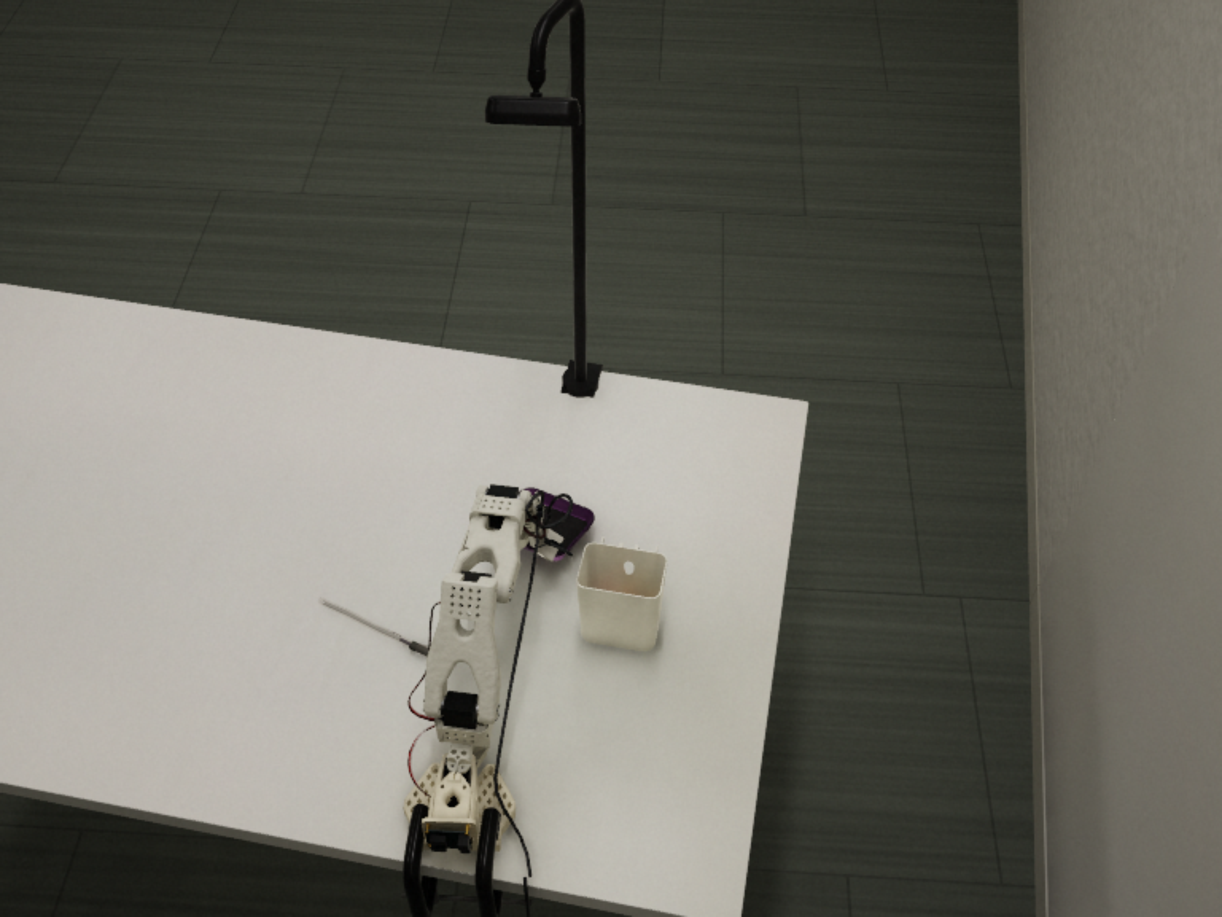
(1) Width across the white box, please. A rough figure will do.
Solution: 0.1 m
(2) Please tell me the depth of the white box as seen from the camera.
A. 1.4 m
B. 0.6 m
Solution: A.
